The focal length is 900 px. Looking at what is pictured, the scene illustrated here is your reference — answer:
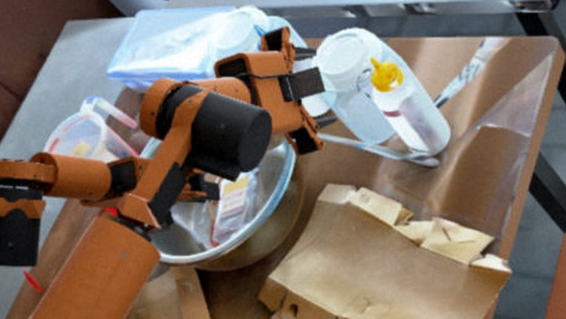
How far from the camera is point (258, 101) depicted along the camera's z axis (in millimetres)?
865

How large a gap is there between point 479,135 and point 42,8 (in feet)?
4.19

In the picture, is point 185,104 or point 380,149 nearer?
point 185,104

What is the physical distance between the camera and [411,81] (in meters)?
1.02

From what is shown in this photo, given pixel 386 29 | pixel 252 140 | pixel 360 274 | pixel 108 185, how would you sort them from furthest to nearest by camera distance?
1. pixel 386 29
2. pixel 360 274
3. pixel 108 185
4. pixel 252 140

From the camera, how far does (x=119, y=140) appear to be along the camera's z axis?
4.213 ft

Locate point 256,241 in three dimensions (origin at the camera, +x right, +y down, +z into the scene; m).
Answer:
(-0.032, 0.099, 1.092)

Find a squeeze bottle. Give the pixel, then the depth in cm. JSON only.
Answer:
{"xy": [415, 107], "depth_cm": 103.0}

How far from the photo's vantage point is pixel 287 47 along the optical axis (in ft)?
3.15

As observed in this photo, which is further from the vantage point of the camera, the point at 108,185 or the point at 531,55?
the point at 531,55

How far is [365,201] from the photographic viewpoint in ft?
3.64

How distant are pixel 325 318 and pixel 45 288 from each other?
503 mm

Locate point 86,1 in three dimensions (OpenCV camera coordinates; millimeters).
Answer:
(-467, -374, 2138)

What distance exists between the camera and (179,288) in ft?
3.85

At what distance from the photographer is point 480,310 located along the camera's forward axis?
0.96m

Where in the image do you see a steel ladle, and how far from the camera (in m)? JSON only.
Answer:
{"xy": [423, 161], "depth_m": 1.092}

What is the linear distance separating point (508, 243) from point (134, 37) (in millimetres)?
712

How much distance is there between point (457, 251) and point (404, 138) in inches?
6.10

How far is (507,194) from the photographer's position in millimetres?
1023
